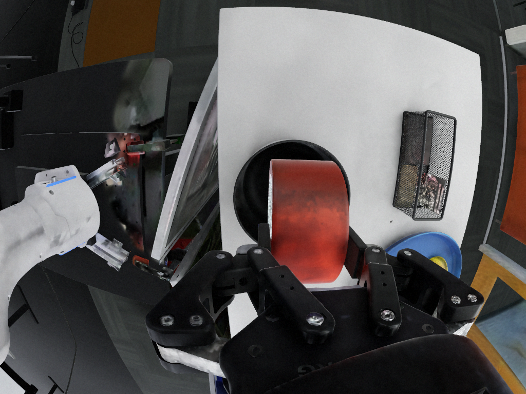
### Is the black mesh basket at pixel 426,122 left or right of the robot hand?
Right

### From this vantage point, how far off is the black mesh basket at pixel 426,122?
247 mm

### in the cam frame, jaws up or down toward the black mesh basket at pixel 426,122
Up

